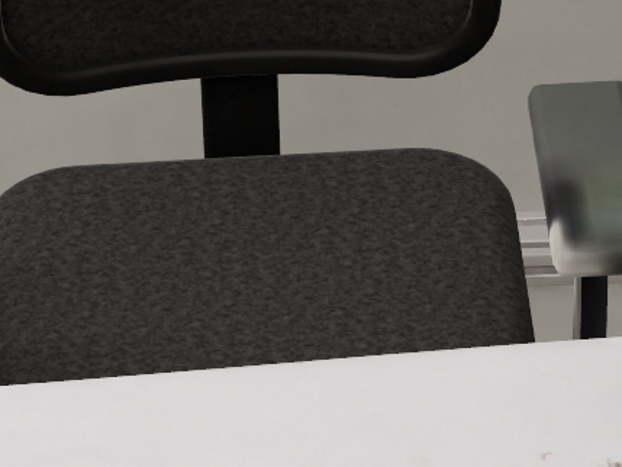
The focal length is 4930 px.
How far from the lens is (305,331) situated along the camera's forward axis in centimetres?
421.8

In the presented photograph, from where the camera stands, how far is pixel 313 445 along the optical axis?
3.766 meters

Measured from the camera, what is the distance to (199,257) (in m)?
4.312

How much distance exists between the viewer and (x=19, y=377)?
13.705 ft

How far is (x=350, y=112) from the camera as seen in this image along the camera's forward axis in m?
5.286

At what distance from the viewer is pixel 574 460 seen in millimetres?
3742

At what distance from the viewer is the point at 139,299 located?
4.263 meters

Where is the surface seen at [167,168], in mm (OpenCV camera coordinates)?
(-129, -58, 4429)

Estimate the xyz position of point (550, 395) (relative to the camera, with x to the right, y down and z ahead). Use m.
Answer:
(0.185, 0.125, 3.811)

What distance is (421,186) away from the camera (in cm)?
439.2

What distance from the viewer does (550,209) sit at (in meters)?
3.971

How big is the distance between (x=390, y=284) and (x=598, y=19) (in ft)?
3.977

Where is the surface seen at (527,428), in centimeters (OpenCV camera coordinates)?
(16.6, 15.0, 377.6)
